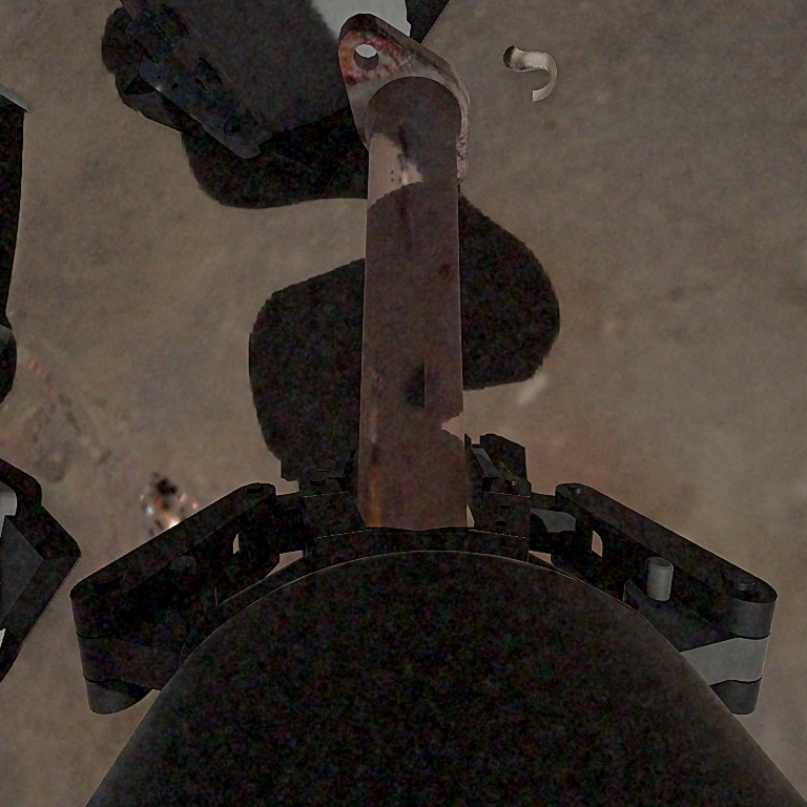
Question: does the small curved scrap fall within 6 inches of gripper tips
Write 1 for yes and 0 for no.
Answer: 0

